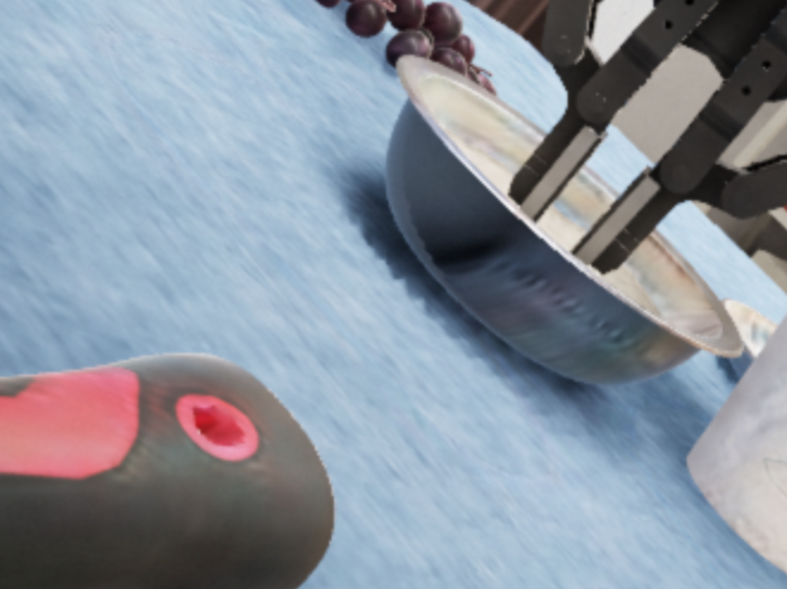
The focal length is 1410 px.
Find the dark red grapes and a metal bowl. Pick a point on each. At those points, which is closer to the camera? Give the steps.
Dark red grapes: pixel (404, 10), depth: about 60.1 cm
Metal bowl: pixel (506, 270), depth: about 37.7 cm
Depths: 37.7 < 60.1
Answer: metal bowl
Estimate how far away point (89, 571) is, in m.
0.166
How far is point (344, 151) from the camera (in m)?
0.447
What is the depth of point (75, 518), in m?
0.161
